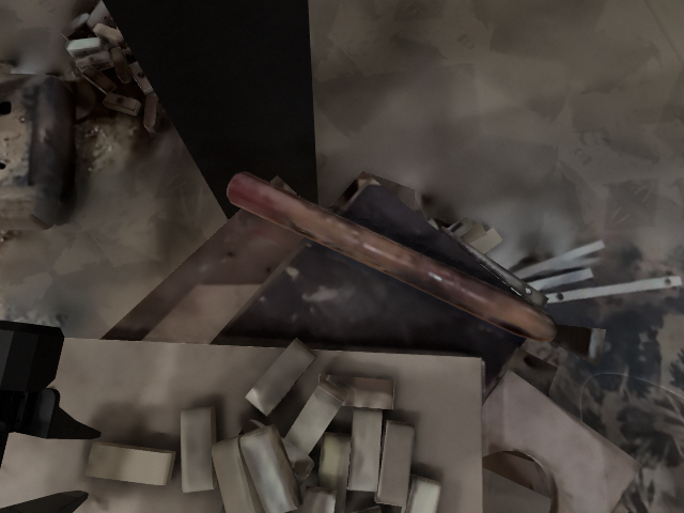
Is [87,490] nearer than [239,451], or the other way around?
[239,451]

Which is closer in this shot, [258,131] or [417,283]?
[417,283]

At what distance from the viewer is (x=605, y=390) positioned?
926 millimetres

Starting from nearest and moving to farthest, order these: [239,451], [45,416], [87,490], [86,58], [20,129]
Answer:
[45,416] → [239,451] → [87,490] → [20,129] → [86,58]

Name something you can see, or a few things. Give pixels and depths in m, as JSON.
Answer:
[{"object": "hammer", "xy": [308, 214], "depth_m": 0.476}, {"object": "pale wood block", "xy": [156, 471], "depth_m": 0.420}, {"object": "wooden block", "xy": [309, 432], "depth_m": 0.423}]

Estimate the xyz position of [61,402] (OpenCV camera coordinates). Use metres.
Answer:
(-0.227, 0.118, 0.450)

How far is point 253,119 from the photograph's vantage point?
0.57 metres

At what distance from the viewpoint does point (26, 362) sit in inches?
12.75

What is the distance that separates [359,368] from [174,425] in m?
0.16

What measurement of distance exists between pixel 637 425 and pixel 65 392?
87.5 cm

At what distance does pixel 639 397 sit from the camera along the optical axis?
923mm

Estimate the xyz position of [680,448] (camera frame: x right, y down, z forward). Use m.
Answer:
(0.570, 0.323, 0.895)

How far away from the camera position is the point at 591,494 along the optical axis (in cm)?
46.7

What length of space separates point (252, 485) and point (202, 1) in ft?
1.15

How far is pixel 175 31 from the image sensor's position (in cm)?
40.9

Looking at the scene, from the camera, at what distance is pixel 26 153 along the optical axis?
3.111ft

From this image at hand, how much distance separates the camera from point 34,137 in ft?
3.13

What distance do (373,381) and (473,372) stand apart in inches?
3.60
